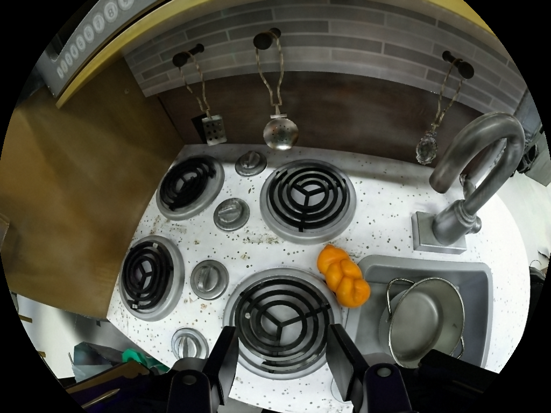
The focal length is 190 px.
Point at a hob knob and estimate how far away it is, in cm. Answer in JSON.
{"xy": [226, 214], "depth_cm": 25.6}
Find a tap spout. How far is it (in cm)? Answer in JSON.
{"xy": [443, 178], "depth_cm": 10.1}
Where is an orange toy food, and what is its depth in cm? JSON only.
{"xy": [338, 273], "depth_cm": 18.6}
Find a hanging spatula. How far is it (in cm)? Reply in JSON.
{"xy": [213, 141], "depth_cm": 25.4}
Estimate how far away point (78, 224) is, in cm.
16.7
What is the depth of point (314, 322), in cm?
16.7
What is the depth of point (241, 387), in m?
0.148
